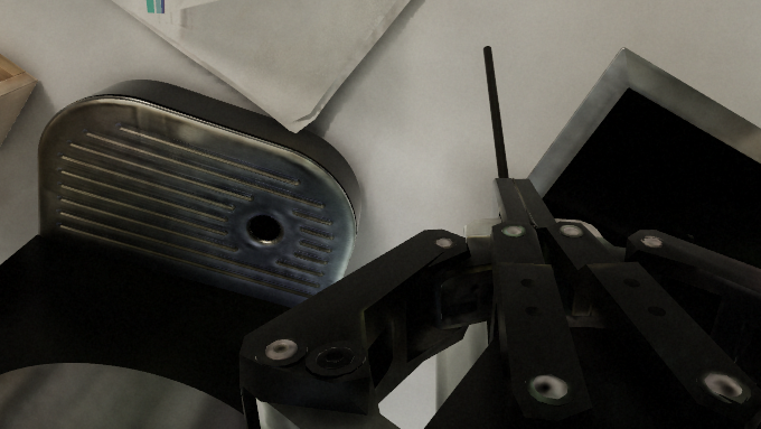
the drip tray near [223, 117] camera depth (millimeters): 299
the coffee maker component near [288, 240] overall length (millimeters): 195
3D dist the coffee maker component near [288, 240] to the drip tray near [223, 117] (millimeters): 86
